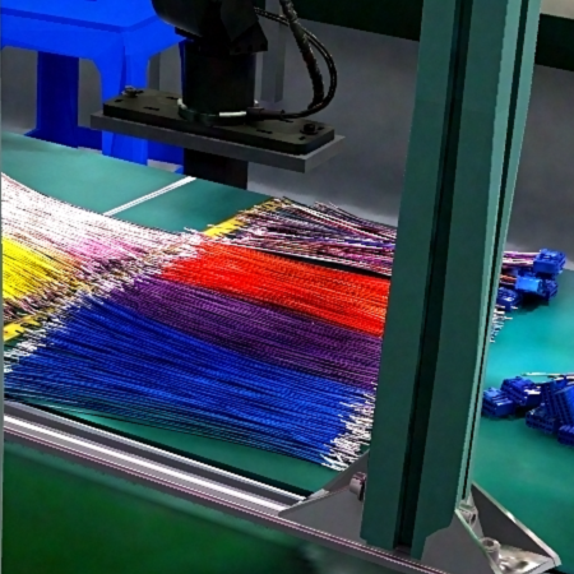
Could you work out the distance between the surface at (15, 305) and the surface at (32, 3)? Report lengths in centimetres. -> 198.9cm.
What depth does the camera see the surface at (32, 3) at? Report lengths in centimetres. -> 302.7cm.
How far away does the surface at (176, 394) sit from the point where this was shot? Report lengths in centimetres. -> 100.2cm.
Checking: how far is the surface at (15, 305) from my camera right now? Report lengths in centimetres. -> 112.4cm.
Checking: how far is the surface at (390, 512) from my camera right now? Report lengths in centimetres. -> 85.5cm.
